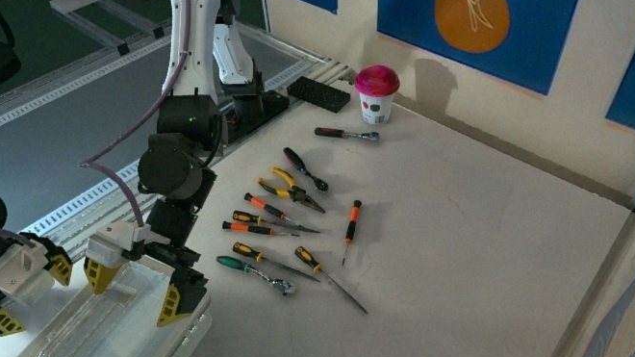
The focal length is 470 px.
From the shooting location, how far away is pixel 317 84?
3.821ft

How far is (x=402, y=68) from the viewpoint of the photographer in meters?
1.122

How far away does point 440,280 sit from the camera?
77.8 centimetres

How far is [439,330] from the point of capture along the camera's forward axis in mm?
716

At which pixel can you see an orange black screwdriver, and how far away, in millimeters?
(280, 216), 884 millimeters

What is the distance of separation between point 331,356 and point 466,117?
637mm

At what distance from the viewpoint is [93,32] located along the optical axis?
4.516 feet

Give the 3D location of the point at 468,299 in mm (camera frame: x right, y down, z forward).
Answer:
(244, 196, 750)

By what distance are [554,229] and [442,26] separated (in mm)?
467

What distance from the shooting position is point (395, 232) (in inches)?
33.63

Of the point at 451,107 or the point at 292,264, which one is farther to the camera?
the point at 451,107

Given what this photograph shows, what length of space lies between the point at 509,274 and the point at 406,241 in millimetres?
181

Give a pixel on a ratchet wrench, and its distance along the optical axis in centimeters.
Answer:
(286, 289), 76.0 centimeters

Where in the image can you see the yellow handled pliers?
(297,191)

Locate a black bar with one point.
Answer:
(336, 101)

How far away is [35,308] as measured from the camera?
790 mm

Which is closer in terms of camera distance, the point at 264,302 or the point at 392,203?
the point at 264,302

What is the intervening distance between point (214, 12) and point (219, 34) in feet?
0.403

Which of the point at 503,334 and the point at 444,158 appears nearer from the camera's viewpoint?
the point at 503,334

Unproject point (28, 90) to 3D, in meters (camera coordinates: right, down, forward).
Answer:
(-0.744, -0.225, 1.244)

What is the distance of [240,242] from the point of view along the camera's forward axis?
859 millimetres
